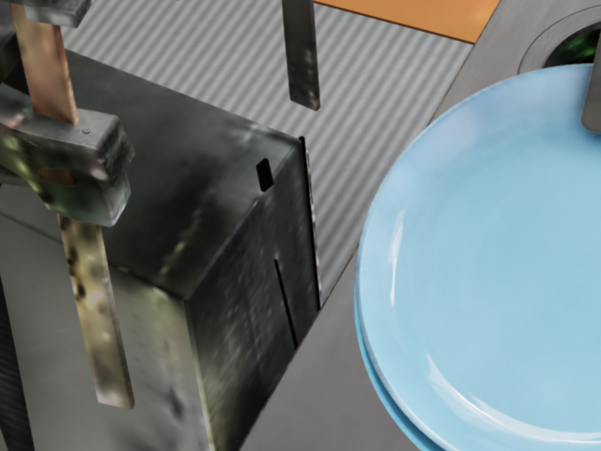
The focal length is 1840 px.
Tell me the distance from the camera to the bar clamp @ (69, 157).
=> About 69 cm from the camera.
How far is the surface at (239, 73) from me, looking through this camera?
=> It's about 175 cm away.
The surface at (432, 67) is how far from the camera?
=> Roughly 174 cm from the viewpoint.
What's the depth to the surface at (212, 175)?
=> Roughly 91 cm from the viewpoint.
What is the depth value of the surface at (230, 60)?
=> About 176 cm from the camera.
